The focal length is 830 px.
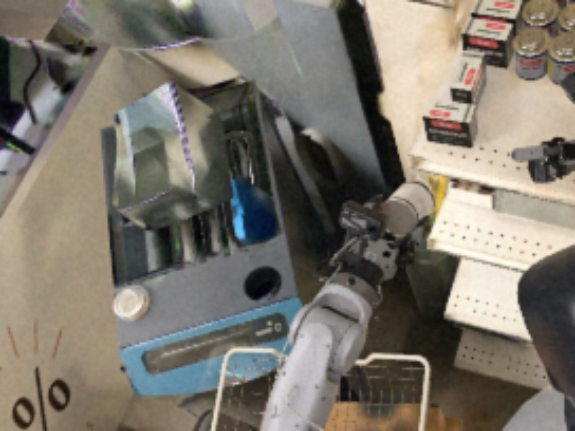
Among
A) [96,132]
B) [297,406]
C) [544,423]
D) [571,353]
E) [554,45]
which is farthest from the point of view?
[96,132]

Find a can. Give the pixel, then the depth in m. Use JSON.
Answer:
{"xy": [525, 70], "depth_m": 1.592}

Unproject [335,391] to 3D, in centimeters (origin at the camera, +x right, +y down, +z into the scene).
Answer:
(7.0, 26.1, 121.5)

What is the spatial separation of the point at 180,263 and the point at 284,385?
3.230ft

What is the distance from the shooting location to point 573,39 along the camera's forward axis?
59.97 inches

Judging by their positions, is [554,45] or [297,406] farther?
[554,45]

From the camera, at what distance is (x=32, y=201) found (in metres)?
2.264

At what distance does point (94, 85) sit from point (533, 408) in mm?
1671

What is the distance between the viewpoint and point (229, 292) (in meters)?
1.955

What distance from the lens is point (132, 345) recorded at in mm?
1953

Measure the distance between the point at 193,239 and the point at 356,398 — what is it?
0.751m

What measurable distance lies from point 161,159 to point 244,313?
426 millimetres

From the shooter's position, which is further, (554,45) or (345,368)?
(554,45)

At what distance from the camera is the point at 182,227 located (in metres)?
2.126

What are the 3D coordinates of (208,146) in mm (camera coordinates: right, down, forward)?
(-192, -165, 2047)

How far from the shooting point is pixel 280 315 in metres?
1.905

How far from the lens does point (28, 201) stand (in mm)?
2250

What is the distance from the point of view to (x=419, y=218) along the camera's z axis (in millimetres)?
1308
